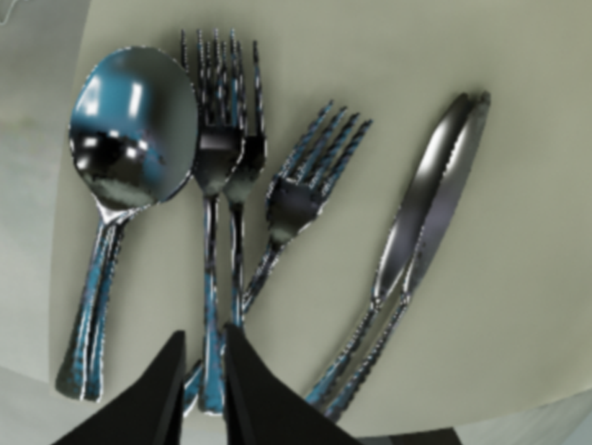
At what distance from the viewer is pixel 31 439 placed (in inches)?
49.69

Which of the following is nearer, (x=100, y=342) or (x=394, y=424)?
(x=100, y=342)

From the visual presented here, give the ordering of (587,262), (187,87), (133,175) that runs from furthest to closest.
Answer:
(587,262) > (133,175) > (187,87)

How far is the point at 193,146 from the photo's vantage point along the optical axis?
0.113 metres

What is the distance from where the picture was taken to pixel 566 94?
0.171m

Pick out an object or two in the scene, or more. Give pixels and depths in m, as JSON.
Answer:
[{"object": "utensil", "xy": [97, 331], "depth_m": 0.153}, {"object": "silver knife", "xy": [421, 260], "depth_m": 0.180}, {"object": "silver fork", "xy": [288, 202], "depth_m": 0.150}]

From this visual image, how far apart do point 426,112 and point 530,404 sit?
36.8 cm

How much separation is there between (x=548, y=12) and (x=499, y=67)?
0.174ft

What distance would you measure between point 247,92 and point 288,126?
2.1 cm

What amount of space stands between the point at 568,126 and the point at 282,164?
0.585 ft

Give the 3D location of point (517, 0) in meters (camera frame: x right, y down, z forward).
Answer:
(0.120, -0.101, 0.142)

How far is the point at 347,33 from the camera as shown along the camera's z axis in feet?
0.434

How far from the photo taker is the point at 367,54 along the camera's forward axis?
13.8cm

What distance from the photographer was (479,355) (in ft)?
0.801

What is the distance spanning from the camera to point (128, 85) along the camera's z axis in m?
0.103

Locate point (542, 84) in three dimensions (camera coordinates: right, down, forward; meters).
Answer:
(0.139, -0.065, 0.164)

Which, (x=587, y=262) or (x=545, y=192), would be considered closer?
(x=545, y=192)

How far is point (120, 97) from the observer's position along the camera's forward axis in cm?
10.5
